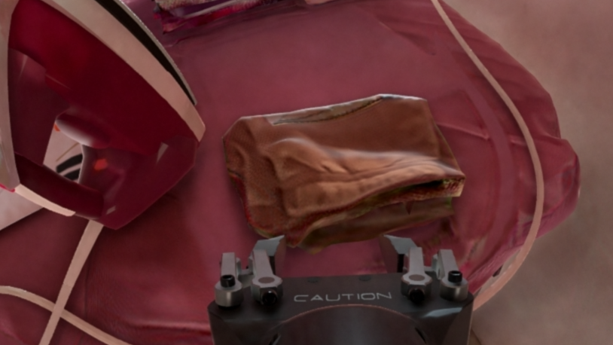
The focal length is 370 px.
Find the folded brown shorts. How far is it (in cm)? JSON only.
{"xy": [365, 173], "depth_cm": 24.6}
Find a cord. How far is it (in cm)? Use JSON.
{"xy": [90, 227], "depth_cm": 22.4}
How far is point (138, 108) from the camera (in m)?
0.192
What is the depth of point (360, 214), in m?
0.241
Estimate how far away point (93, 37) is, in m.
0.149
